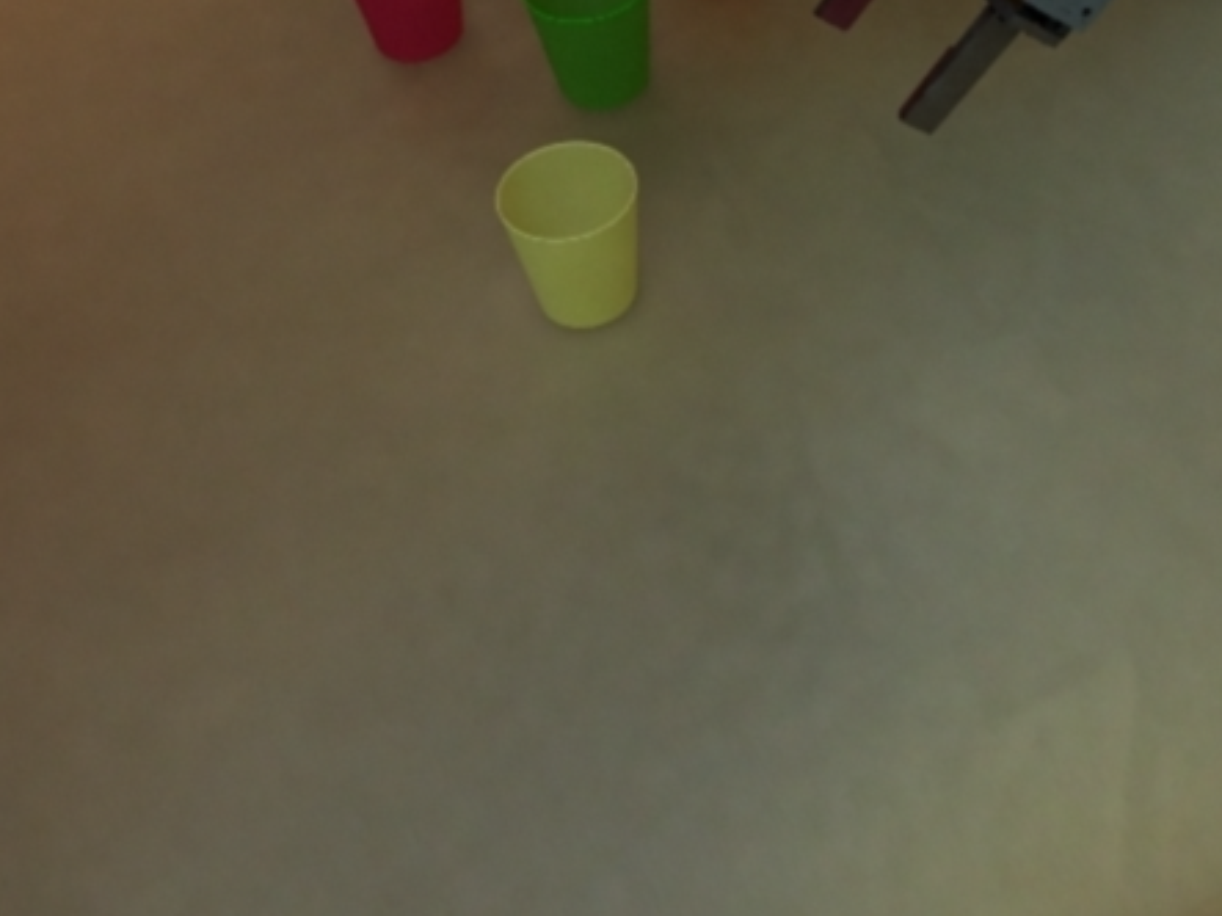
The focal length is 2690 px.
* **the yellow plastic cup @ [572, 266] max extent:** 0.10 m
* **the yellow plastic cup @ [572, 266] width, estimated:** 0.07 m
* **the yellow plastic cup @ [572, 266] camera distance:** 1.45 m
